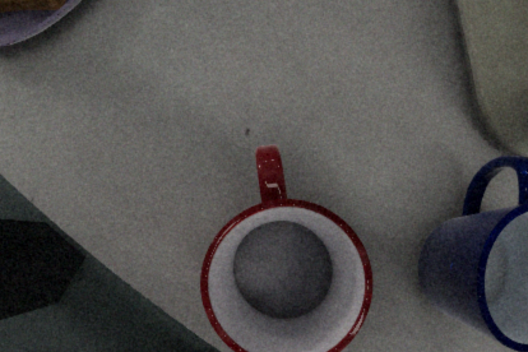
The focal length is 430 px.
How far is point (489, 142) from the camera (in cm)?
28.0
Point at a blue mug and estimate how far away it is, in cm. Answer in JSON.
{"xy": [478, 263], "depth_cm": 17.9}
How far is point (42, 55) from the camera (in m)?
0.28
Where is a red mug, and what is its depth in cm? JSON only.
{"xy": [276, 279], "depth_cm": 26.3}
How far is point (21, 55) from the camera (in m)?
0.28
